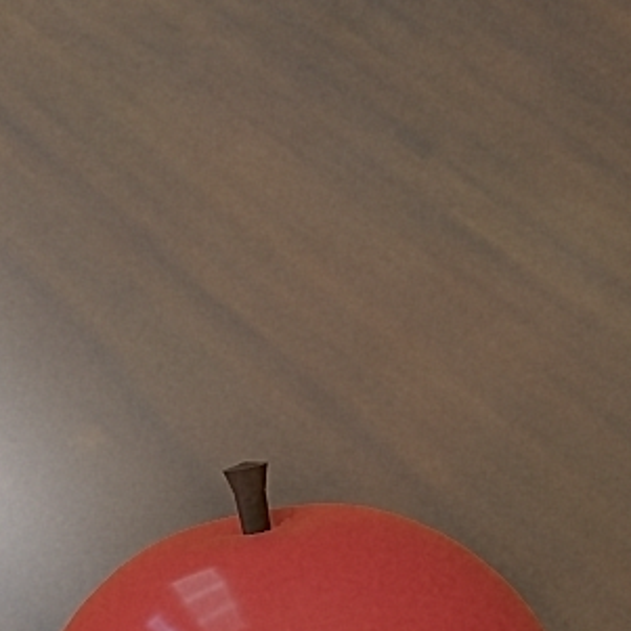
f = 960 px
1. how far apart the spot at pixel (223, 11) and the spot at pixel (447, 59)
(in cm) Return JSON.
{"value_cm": 4.0}
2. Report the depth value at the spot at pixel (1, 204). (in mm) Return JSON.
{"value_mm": 157}
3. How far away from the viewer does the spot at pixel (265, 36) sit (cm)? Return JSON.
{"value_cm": 17.4}
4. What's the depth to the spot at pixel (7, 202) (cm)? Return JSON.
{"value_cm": 15.8}
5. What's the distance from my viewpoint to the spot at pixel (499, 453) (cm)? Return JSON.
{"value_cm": 14.7}
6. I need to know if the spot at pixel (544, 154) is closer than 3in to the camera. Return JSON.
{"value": false}
